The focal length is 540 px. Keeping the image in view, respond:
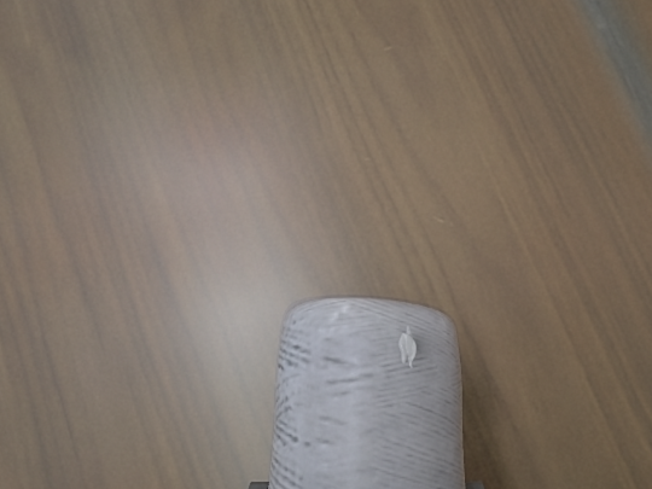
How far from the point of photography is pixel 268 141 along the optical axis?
0.793ft

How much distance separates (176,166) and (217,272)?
0.05 metres

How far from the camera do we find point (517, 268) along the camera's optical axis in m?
0.22

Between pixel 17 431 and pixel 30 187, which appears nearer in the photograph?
pixel 17 431

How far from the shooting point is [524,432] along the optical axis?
206 mm

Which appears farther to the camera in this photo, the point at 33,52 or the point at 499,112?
the point at 33,52

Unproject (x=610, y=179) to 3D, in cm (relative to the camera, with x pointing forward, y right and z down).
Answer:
(22.3, 12.2, -2.8)

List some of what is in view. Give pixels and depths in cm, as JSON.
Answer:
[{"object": "white string roll", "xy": [349, 380], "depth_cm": 12.0}]

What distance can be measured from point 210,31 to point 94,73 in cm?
5.6

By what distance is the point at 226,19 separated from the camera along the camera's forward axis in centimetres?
25.6

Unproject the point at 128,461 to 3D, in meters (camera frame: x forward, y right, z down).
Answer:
(0.220, -0.079, 0.088)

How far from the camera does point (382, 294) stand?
0.22 m

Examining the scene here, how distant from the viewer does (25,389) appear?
0.755 feet

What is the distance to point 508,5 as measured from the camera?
0.799ft

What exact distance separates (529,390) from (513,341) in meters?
0.02

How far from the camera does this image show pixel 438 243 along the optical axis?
225 millimetres

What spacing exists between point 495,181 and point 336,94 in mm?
80

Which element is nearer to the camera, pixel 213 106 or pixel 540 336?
pixel 540 336
